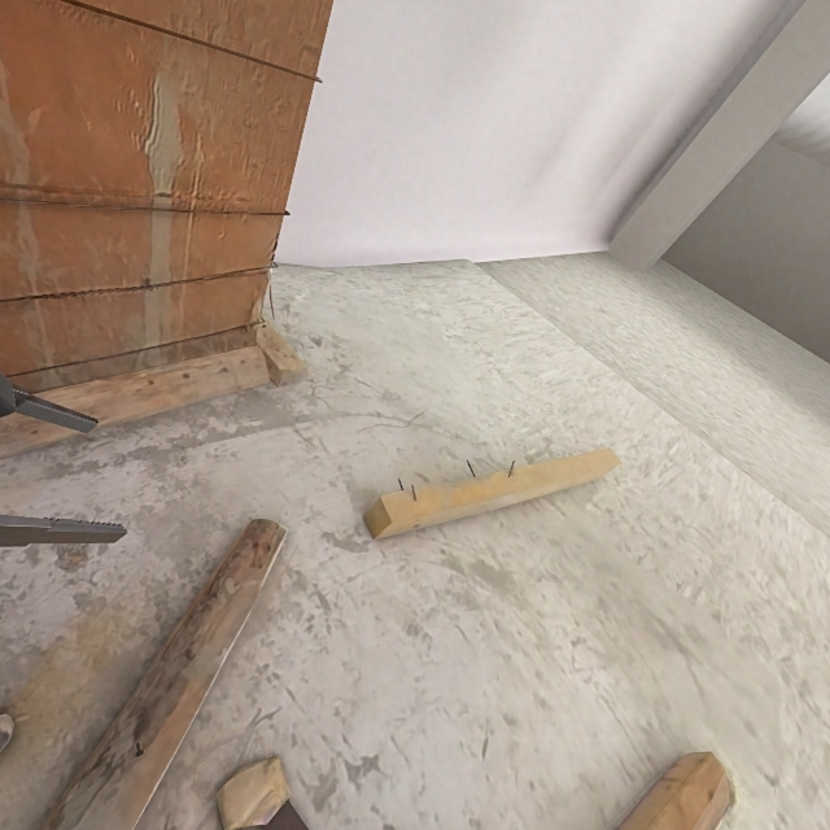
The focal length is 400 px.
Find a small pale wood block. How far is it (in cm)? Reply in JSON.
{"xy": [256, 795], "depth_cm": 31.7}
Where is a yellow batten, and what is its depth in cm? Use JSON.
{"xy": [445, 498], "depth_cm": 53.3}
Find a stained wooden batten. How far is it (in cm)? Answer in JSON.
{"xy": [144, 745], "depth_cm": 29.2}
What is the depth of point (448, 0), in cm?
80.8
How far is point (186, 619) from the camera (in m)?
0.364
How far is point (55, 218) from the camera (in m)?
0.351
